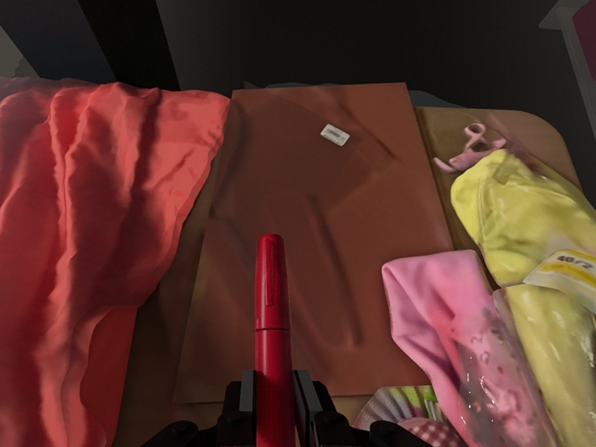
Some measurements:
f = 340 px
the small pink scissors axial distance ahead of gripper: 18.1 centimeters
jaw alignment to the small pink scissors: right 22.2 centimeters; up 16.3 centimeters
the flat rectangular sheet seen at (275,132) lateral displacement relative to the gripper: right 1.3 centimeters
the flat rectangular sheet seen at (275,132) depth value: 34.5 centimeters
